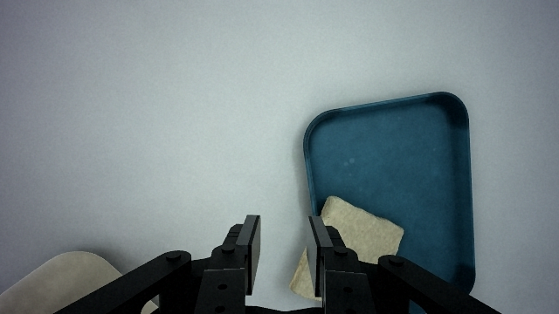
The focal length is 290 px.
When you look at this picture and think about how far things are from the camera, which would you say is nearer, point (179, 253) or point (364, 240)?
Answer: point (179, 253)
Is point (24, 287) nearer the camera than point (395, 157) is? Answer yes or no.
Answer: yes
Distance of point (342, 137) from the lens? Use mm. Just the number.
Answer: 289
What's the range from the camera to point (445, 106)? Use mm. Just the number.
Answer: 298
